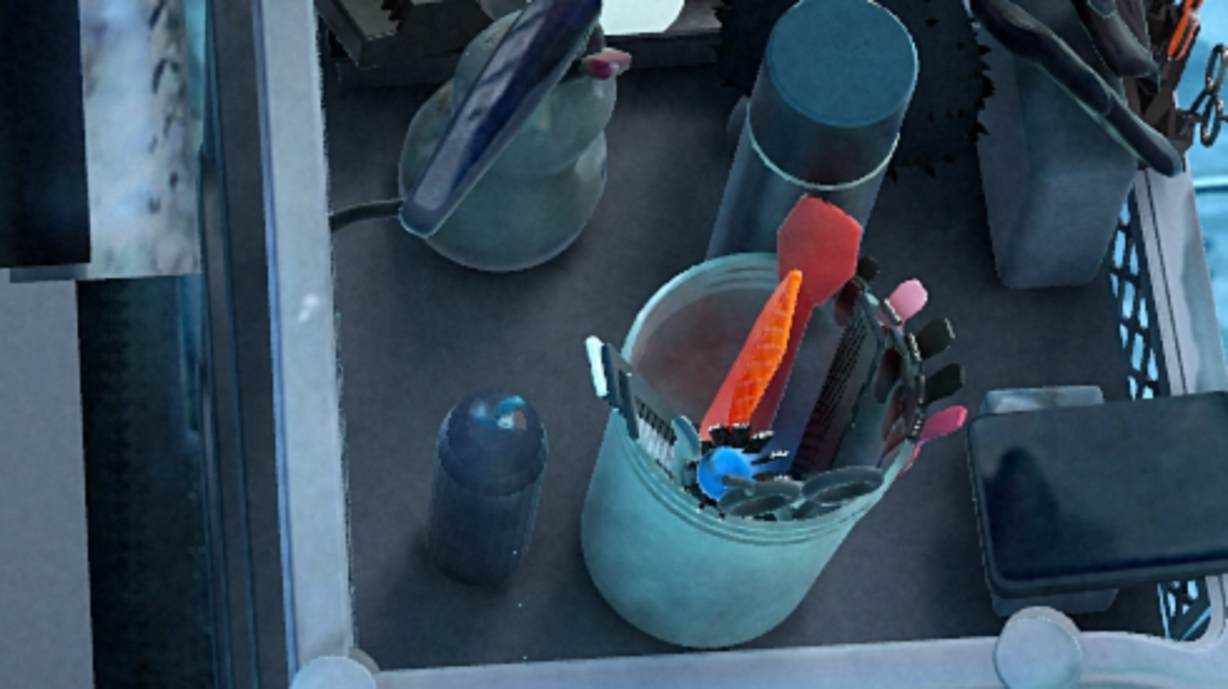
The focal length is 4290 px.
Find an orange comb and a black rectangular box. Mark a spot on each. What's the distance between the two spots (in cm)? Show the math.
Orange comb: pixel (770, 352), depth ≈ 154.5 cm
Black rectangular box: pixel (1083, 494), depth ≈ 165.6 cm
Difference in the image plane ≈ 14.4 cm
Depth difference = 165.6 - 154.5 = 11.1 cm
Straight-line distance = √(difference in the image plane² + depth difference²) = √(14.4² + 11.1²) = 18.2 cm
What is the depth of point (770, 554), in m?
1.577
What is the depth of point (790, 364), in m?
1.637
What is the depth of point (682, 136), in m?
1.784
